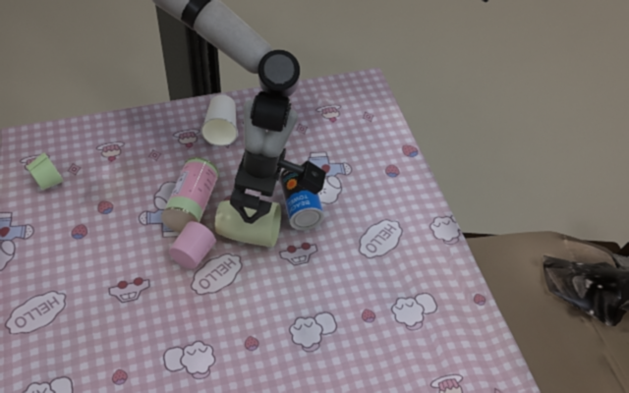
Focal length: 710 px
### Looking at this photo, what's the depth of the light green cup at 40,174, in feet?
4.4 ft.

### What's the distance from my viewpoint to the spot at 573,275, in feet?
5.2 ft.

### When you look at this photo, can you tell me which of the two, the spot at 210,73 or the black plastic bag at 604,300, is positioned farther away from the camera that took it?
The spot at 210,73.

### The white paper cup at 219,132: less than 2 ft from camera?
No.

### Quick one: depth of the spot at 208,28, in feet?
3.5 ft.

### Which is further into the scene, the spot at 200,53 or the spot at 288,133?
The spot at 200,53.

